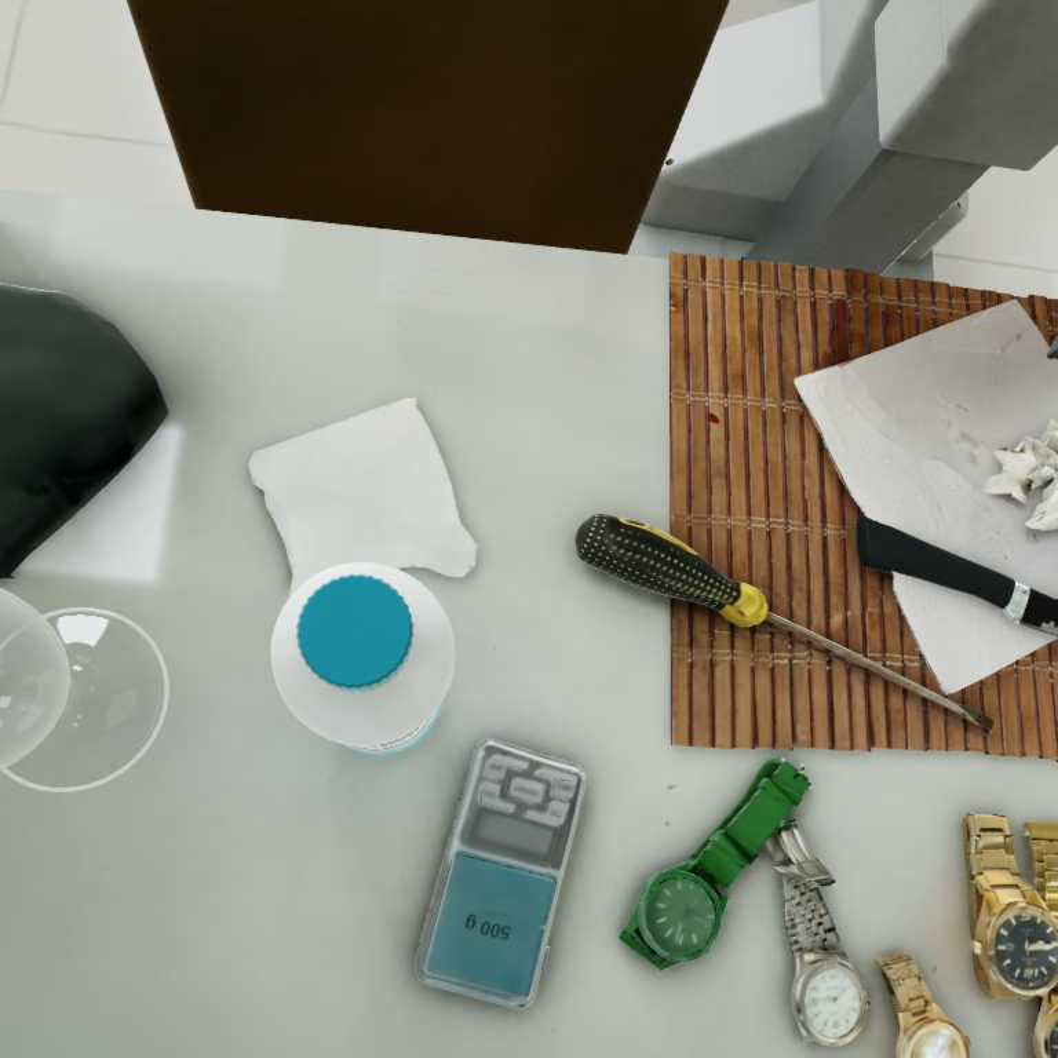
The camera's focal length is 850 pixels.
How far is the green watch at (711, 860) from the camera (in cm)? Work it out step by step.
Physical span ≈ 12.9 cm
Opposite edges: (648, 962), (776, 759)
Apparent span = √((776 - 648)² + (962 - 759)²) = 240 px
Depth = focal length × physical span / apparent span = 850 × 12.9 / 240 = 45.7 cm
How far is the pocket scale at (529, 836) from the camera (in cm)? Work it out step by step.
Physical span ≈ 6.3 cm
Opposite edges: (443, 857), (560, 889)
Apparent span = √((560 - 443)² + (889 - 857)²) = 121 px
Depth = focal length × physical span / apparent span = 850 × 6.3 / 121 = 44.3 cm
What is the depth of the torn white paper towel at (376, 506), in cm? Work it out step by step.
Physical span ≈ 9.9 cm
Opposite edges: (282, 538), (450, 482)
Apparent span = √((450 - 282)² + (538 - 482)²) = 177 px
Depth = focal length × physical span / apparent span = 850 × 9.9 / 177 = 47.5 cm
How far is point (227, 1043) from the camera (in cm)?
42.2
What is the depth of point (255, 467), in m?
0.485
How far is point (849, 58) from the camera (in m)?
1.036
